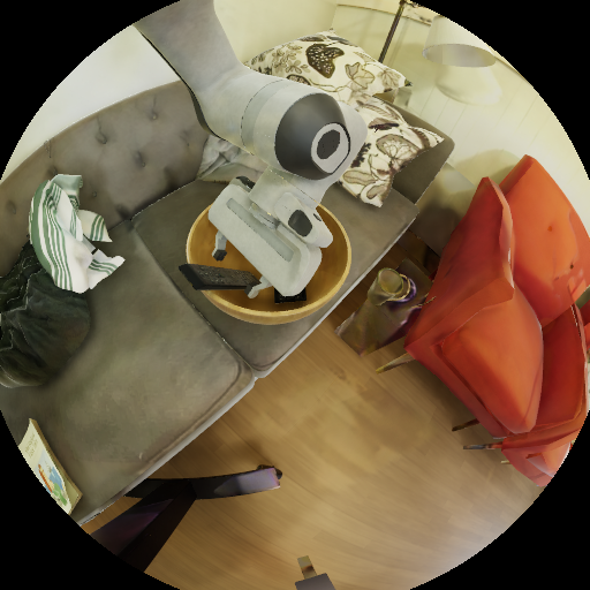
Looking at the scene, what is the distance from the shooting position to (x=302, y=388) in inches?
29.84

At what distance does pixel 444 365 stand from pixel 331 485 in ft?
1.95

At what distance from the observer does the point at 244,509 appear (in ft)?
1.63

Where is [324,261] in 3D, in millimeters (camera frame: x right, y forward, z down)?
(58, 423, -67)

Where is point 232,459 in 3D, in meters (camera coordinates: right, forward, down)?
(-0.221, 0.592, 0.577)

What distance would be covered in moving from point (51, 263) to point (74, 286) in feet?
0.28

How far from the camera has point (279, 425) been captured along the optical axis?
68.1 centimetres

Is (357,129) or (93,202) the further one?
(93,202)

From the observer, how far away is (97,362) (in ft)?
0.94

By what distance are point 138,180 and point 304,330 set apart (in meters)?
0.61

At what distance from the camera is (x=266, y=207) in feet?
0.81

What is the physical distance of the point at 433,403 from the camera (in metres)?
0.79

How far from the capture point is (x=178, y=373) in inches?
12.71

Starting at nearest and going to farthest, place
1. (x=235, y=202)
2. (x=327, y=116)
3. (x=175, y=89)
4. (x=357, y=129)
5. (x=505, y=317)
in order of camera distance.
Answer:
1. (x=327, y=116)
2. (x=357, y=129)
3. (x=235, y=202)
4. (x=175, y=89)
5. (x=505, y=317)

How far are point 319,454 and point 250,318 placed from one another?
2.219ft

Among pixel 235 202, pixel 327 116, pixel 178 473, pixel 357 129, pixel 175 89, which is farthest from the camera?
pixel 178 473

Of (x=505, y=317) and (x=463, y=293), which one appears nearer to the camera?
(x=463, y=293)

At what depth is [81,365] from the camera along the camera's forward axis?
0.890ft

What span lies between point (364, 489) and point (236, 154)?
128.9 cm

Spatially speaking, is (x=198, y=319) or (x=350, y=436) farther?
(x=350, y=436)

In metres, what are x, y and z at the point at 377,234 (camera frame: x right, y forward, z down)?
(0.234, 0.574, -0.172)

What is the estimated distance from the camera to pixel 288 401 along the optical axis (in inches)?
28.66

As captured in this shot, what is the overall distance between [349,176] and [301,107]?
1.667 ft
